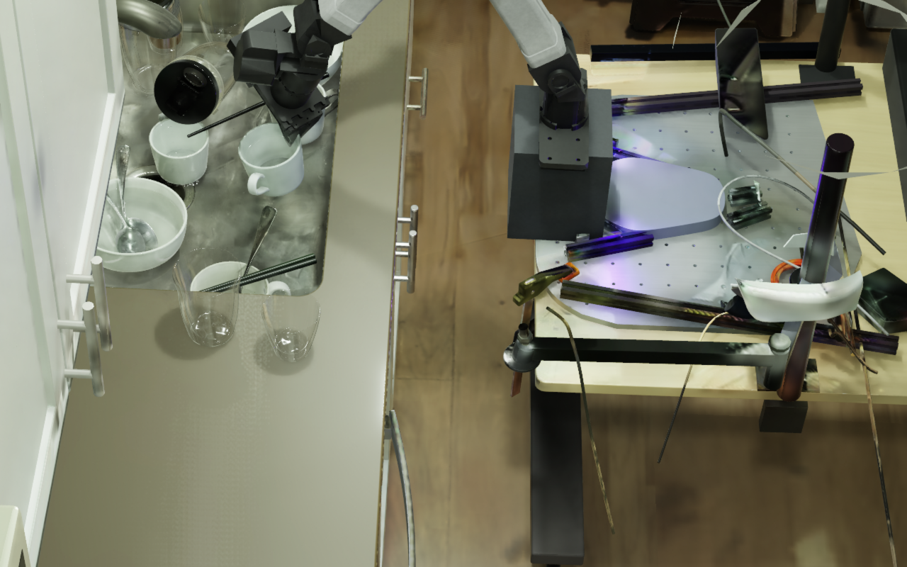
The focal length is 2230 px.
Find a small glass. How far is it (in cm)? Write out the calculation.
Position in the image: (294, 343)
Edge pixels: (281, 359), (295, 289)
Span in pixels = sqrt((295 - 281)**2 + (359 - 289)**2) = 71 px
Real span ~ 9.2 cm
Distance from the camera = focal length * real span / span in pixels = 2230 * 9.2 / 71 = 289.0 cm
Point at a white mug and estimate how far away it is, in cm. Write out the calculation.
Position in the image: (271, 176)
Edge pixels: (266, 123), (275, 196)
Span in pixels = sqrt((275 - 266)**2 + (196 - 123)**2) = 74 px
Real span ~ 10.6 cm
Distance from the camera = focal length * real span / span in pixels = 2230 * 10.6 / 74 = 319.4 cm
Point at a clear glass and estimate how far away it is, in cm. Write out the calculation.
Position in the image: (212, 320)
Edge pixels: (206, 246), (206, 346)
Span in pixels = 346 - 246 = 100 px
Real span ~ 13.2 cm
Distance from the camera = focal length * real span / span in pixels = 2230 * 13.2 / 100 = 294.4 cm
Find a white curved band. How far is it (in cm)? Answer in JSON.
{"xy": [808, 298], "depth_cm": 282.6}
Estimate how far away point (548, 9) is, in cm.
473.1
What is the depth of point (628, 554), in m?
3.814
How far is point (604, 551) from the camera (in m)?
3.817
